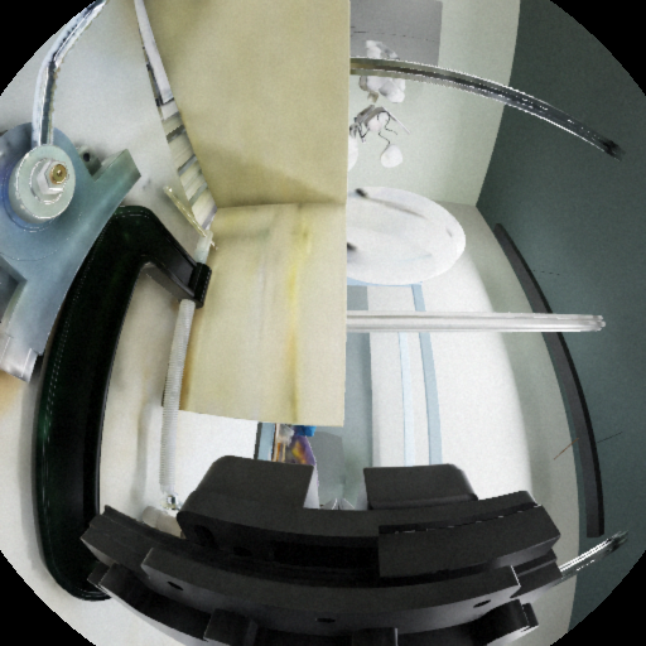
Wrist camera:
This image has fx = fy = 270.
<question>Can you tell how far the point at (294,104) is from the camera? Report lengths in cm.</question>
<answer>19.3 cm</answer>
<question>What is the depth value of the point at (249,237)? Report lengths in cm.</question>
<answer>29.0 cm</answer>
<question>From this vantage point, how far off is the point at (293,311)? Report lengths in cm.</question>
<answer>24.8 cm</answer>
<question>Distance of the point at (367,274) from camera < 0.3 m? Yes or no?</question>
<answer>no</answer>
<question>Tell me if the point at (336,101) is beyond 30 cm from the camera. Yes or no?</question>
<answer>no</answer>
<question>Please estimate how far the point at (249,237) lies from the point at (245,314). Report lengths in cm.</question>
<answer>9.9 cm</answer>
